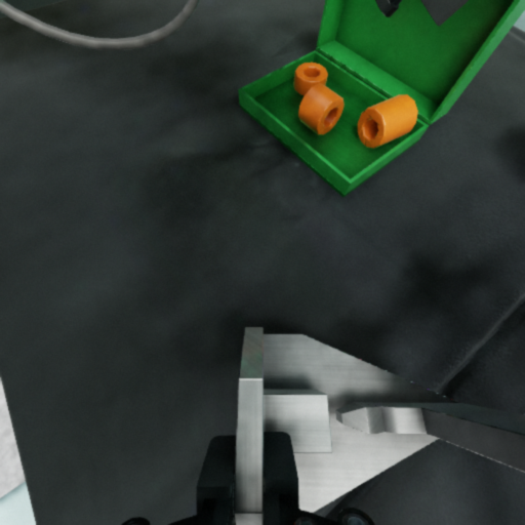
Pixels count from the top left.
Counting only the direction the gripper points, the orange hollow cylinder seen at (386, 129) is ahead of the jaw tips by ten centimetres.
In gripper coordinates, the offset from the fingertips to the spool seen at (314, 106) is four centimetres to the right, nineteen centimetres up and eleven centimetres forward.
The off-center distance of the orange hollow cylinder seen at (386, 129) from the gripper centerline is ten centimetres to the right.
